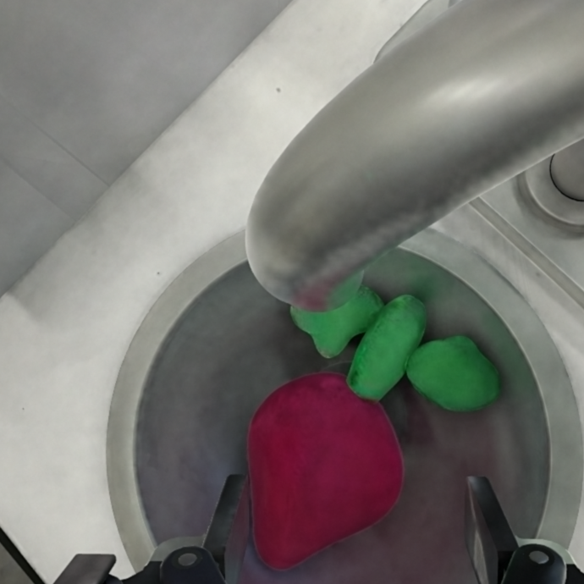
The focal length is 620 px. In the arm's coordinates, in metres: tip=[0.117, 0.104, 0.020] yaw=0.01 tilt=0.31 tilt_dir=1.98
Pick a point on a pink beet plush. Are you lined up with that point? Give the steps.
Pink beet plush: at (301, 484)
Going straight down, the gripper lands at: (366, 472)
Error right in the picture ≈ -0.022 m
Error up in the picture ≈ -0.003 m
Picture right, in the arm's axes = (cos(yaw), sin(yaw)) = (cos(0.01), sin(0.01)) = (1.000, 0.010)
Picture up, in the arm's axes = (-sin(yaw), cos(yaw)) = (-0.010, 1.000)
Move = error right × picture right + error up × picture up = -0.022 × (1.000, 0.010) + (-0.003) × (-0.010, 1.000) = (-0.022, -0.003) m
Goal = tip + move = (0.117, 0.104) + (-0.022, -0.003) = (0.095, 0.101) m
Distance to move = √((-0.022)² + (-0.003)²) = 0.022 m
Lined up (within 0.02 m)? 0.022 ≥ 0.02, so no
